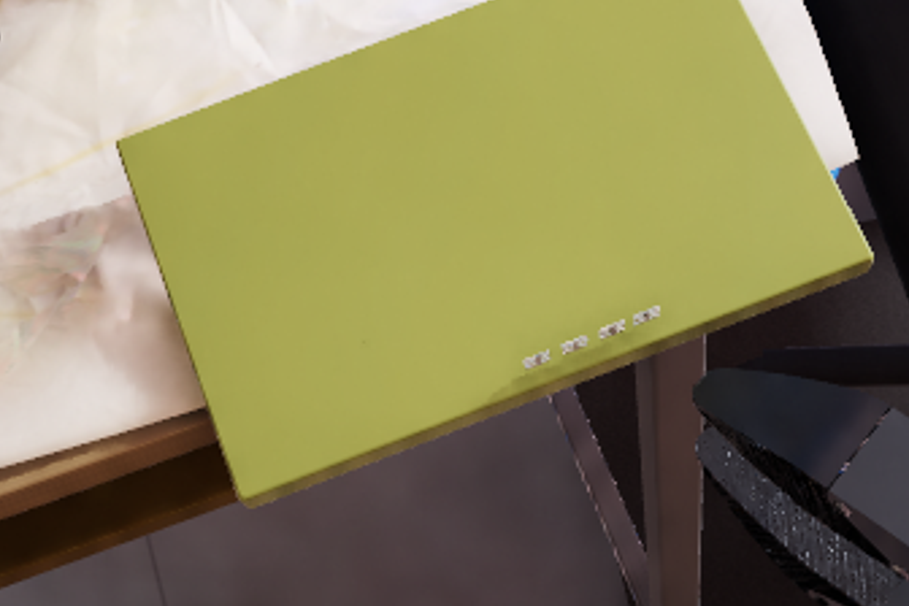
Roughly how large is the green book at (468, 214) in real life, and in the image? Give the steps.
True size ≈ 20.3 cm
Edge pixels: (179, 326), (789, 92)
Apparent size = sqrt((789 - 179)^2 + (326 - 92)^2) = 653 px
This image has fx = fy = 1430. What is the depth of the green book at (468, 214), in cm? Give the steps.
Depth = focal length * true size / apparent size = 1430 * 20.3 / 653 = 44.5 cm
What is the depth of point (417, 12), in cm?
50.3
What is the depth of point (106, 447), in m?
0.443
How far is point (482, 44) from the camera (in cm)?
46.1
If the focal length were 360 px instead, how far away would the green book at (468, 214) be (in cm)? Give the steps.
Depth = focal length * true size / apparent size = 360 * 20.3 / 653 = 11.2 cm
